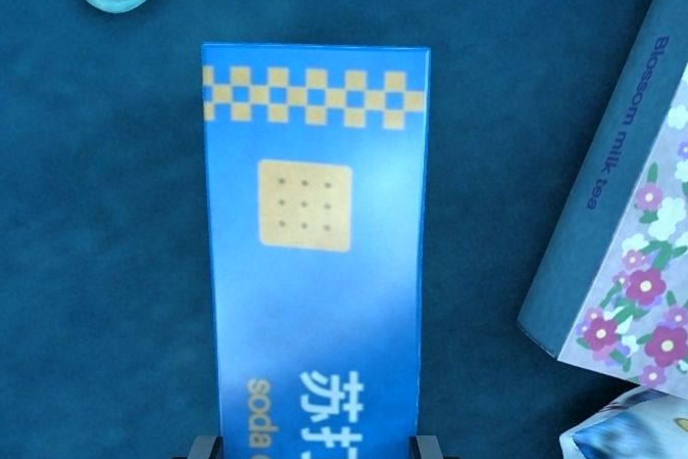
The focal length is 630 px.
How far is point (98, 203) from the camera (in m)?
0.255
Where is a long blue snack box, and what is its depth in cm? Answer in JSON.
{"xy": [343, 417], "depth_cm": 15.4}
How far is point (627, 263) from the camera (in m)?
0.234
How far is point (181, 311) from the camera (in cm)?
26.7
